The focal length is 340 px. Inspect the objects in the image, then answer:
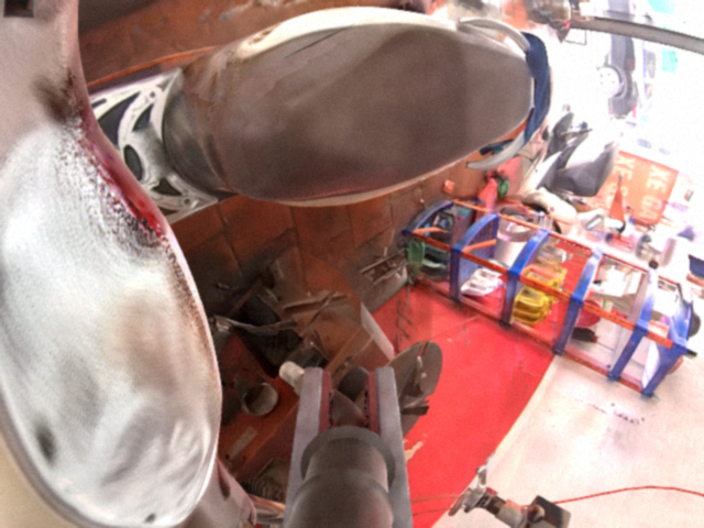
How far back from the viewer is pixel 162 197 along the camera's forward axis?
773 mm

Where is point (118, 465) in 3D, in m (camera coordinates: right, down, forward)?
(-0.091, 0.079, 0.096)

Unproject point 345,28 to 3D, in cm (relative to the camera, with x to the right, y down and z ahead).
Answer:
(-1.1, -41.9, 51.0)

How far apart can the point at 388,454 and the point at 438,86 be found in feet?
2.26

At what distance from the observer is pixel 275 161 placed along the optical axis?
485mm

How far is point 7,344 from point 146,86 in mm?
808

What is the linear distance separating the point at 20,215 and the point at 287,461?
50.45 inches

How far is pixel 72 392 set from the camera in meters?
0.09

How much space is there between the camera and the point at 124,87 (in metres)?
0.60

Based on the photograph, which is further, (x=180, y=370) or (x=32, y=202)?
(x=180, y=370)

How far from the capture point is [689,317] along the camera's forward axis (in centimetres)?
103.1

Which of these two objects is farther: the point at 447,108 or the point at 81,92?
the point at 447,108

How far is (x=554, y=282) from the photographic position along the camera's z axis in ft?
5.64

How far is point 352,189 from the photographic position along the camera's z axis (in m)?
0.66

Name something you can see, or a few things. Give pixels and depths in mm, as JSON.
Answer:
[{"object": "yellow oil bottle", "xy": [537, 301], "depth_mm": 1685}, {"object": "open metal pot", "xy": [257, 400], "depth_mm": 1066}, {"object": "blue cloth", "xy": [536, 62], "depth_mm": 695}]

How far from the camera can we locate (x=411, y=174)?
725 millimetres

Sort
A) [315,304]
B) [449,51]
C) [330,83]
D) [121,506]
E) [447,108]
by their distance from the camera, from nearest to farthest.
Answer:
[121,506] → [330,83] → [449,51] → [447,108] → [315,304]

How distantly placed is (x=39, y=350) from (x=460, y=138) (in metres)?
0.79
